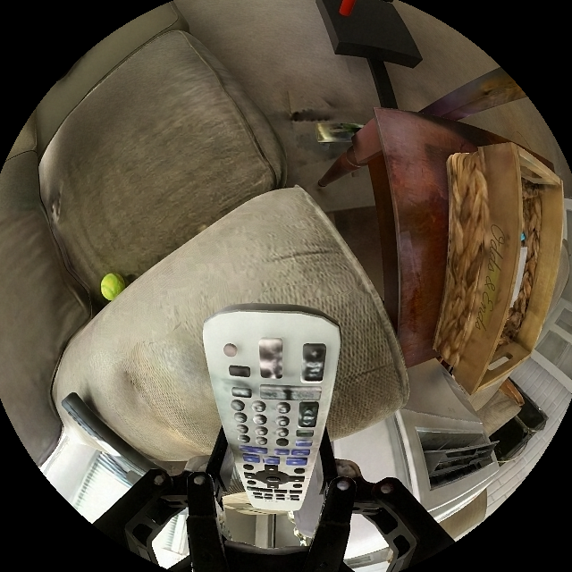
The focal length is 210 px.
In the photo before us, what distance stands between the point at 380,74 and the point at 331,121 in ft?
1.035

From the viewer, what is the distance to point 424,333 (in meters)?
0.278

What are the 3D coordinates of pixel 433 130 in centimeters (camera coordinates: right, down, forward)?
(20.0, -21.3, 18.3)

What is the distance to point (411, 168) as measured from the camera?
20.3cm

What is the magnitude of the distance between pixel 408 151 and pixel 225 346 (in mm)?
287

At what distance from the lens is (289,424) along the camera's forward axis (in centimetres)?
7.9

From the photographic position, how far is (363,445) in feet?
0.723

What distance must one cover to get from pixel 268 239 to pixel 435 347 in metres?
0.308

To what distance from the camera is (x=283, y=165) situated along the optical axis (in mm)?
359

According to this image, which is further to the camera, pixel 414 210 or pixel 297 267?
pixel 414 210

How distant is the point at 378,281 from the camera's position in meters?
0.859

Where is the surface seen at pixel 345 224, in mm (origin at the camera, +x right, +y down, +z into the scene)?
(231, -238, 779)

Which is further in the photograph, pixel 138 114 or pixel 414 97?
pixel 414 97

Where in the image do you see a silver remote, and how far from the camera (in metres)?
[256, 407], 0.075 metres

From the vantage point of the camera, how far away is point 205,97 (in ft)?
0.886

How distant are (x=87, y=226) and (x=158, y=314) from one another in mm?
429

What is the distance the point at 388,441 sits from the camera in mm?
198

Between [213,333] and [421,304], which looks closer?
[213,333]

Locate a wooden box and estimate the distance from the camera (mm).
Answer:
(481, 246), 167 mm
